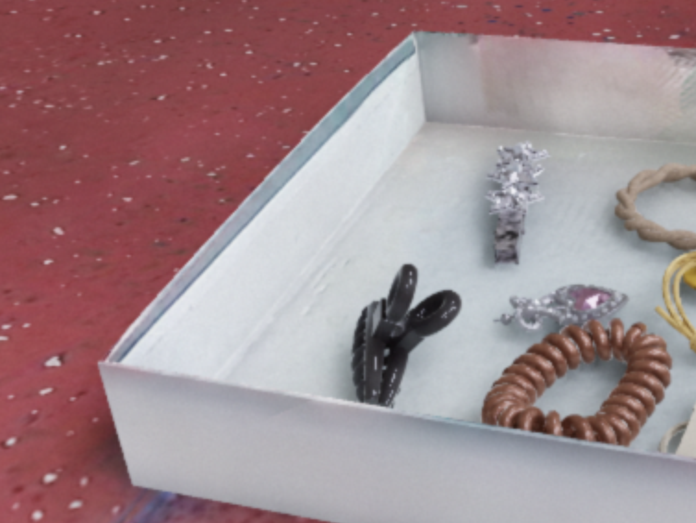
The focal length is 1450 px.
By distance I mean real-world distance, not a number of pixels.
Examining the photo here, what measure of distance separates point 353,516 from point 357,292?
0.339 ft

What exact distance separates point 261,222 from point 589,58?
0.139 meters

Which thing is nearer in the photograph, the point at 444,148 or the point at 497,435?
the point at 497,435

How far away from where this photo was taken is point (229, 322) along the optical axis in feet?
1.358

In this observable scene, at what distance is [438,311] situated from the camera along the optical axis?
1.245ft

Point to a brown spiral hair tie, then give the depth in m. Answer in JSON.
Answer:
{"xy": [648, 383], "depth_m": 0.359}

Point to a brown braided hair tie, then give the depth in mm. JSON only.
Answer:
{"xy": [672, 239], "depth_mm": 429}

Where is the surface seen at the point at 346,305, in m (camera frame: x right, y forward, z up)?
(-0.001, 0.432, -0.013)

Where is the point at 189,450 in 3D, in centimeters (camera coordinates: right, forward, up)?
(-3.9, 36.0, -4.7)

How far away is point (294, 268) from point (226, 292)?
41 millimetres

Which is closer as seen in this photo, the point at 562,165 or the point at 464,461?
the point at 464,461

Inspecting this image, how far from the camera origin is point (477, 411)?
37.9cm

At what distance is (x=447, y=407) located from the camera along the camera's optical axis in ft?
1.253

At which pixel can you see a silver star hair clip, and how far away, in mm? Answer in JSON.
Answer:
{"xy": [508, 218], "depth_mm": 447}

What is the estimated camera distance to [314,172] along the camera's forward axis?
1.499ft

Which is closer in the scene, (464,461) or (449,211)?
(464,461)

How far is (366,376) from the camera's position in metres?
0.376

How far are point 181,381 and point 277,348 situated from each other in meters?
0.072

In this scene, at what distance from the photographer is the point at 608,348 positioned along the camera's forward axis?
38.0 centimetres

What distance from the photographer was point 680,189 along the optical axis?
0.468 m
